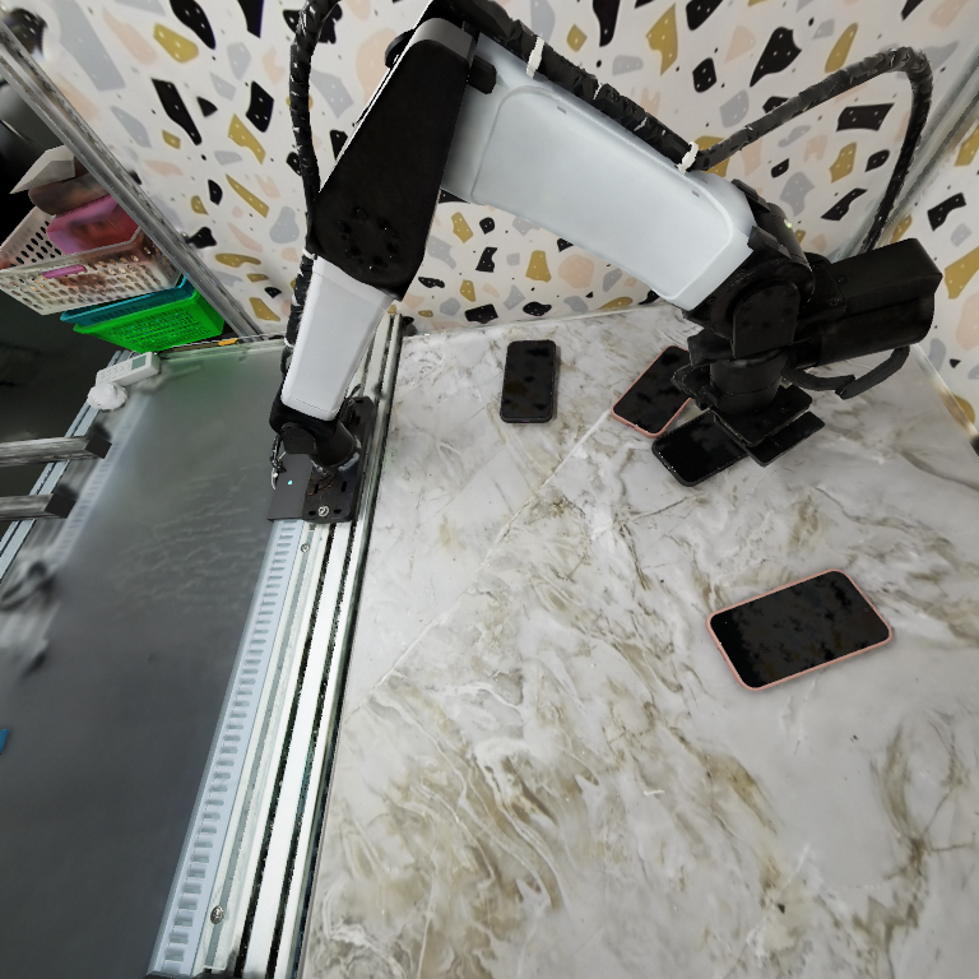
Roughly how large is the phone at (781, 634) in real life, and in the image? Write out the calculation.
Real size ≈ 14.6 cm
Edges: (726, 655), (868, 602)
Size in the image = √((868 - 726)² + (655 - 602)²) = 152 px
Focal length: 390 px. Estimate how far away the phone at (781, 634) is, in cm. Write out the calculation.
Depth = focal length · real size / size in the image = 390 · 14.6 / 152 = 37.5 cm
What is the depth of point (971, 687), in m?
0.343
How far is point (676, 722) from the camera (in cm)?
36.5
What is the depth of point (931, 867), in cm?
29.9
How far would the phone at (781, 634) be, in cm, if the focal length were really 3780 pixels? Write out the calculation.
Depth = focal length · real size / size in the image = 3780 · 14.6 / 152 = 363.1 cm
